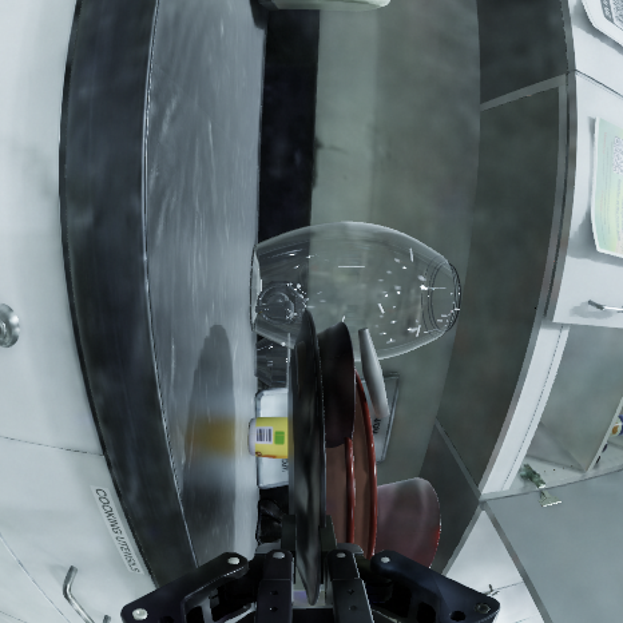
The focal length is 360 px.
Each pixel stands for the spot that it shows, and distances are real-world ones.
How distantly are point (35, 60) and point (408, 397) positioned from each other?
0.901 m

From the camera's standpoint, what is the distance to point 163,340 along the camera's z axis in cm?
15.4

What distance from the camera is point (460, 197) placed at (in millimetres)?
717

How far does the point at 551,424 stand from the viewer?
80.8cm

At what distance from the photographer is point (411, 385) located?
0.849 meters

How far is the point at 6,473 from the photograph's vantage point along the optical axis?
0.565 ft

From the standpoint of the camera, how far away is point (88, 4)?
9.4cm

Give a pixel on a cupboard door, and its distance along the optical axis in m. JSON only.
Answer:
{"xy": [612, 296], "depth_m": 0.466}

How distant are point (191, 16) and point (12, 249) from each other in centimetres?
14.9

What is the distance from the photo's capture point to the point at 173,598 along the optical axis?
90 millimetres

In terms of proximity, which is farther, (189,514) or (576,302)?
(576,302)

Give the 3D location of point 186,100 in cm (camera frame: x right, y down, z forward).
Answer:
(-6.3, -11.1, 16.0)

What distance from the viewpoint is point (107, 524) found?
0.187 metres

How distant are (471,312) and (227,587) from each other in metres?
0.746

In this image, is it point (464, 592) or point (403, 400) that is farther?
point (403, 400)

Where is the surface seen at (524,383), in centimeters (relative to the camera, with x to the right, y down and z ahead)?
(36.1, 11.3, 53.1)

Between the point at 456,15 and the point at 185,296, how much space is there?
868mm

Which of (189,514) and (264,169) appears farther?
(264,169)
